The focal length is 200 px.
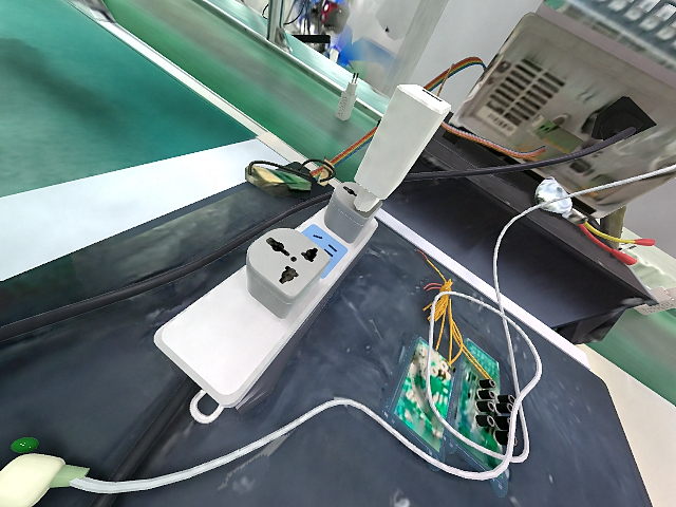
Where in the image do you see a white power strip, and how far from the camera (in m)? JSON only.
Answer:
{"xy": [214, 351], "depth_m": 0.095}

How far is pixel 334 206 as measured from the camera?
0.502 feet

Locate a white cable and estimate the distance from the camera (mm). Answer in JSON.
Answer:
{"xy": [99, 487], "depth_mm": 76}

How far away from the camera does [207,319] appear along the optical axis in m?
0.10

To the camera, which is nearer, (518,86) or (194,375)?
(194,375)

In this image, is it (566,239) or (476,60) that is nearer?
(566,239)

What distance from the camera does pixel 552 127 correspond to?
0.697ft

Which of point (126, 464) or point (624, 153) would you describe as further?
point (624, 153)

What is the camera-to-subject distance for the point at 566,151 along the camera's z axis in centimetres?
21.7

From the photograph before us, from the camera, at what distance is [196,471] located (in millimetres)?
89

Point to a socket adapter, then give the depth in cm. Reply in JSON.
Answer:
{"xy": [287, 274], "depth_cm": 9.8}

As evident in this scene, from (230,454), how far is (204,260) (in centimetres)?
10.5

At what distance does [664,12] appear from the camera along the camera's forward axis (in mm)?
142

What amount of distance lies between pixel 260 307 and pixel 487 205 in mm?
238

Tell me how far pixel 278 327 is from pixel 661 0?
1.110 ft

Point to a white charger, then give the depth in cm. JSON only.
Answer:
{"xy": [398, 127], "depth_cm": 10.2}

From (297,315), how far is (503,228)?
0.764 feet

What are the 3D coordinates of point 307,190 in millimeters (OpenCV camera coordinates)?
(-32, -68, 219)

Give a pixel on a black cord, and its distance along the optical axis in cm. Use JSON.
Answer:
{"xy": [85, 305], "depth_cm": 9.8}

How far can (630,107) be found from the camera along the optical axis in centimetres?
18.6

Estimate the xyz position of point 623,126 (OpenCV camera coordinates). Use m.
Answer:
(0.258, -0.115, 0.184)

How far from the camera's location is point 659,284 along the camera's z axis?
50.8cm

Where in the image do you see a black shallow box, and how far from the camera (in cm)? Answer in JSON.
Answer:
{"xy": [571, 289], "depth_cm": 21.7}
